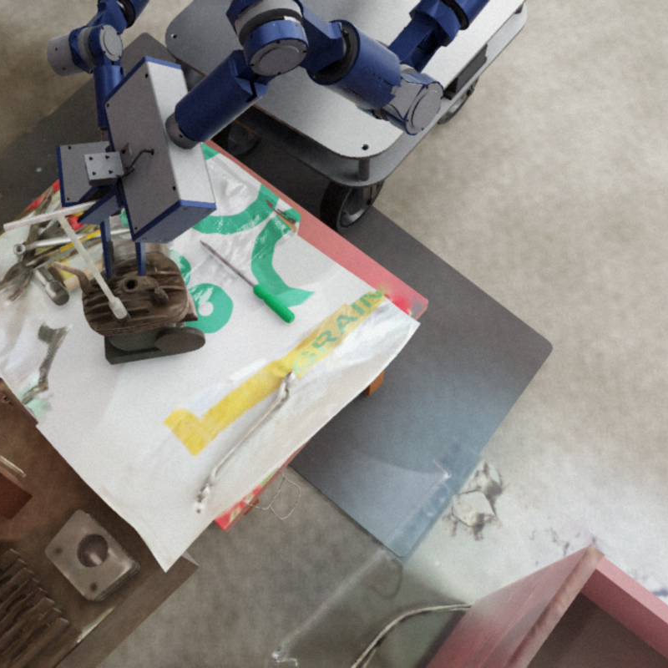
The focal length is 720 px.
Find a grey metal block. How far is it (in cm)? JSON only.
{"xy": [93, 580], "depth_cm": 108.4}
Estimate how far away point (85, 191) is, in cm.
98.3
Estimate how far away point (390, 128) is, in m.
1.224
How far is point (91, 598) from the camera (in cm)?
107.4
